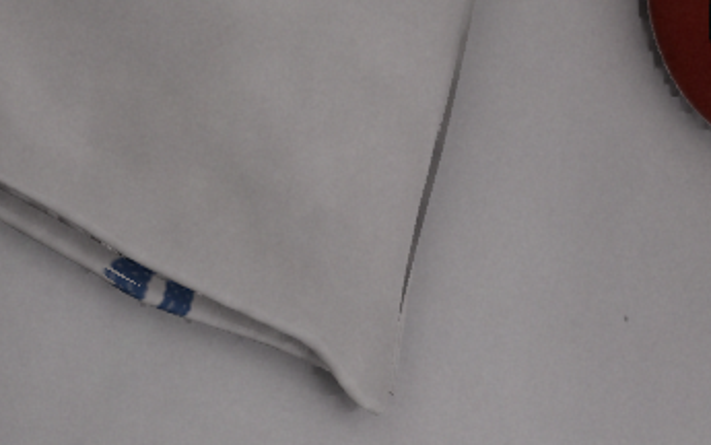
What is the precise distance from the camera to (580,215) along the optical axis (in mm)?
1359

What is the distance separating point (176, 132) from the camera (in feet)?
4.060

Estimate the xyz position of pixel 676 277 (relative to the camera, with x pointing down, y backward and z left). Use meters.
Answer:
(0.015, -1.381, -0.088)

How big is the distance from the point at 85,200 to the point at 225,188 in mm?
46

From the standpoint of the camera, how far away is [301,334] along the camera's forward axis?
1.259 metres

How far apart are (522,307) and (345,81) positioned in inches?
3.68

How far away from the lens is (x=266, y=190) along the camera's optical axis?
1.256 meters

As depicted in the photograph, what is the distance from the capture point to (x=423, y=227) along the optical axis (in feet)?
4.321

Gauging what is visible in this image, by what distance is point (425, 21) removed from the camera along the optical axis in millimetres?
1306

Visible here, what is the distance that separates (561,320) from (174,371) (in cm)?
14.1

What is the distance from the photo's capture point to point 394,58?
1.296 meters

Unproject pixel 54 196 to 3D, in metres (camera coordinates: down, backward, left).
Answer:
(-0.006, -1.207, 0.072)

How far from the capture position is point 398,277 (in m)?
1.286
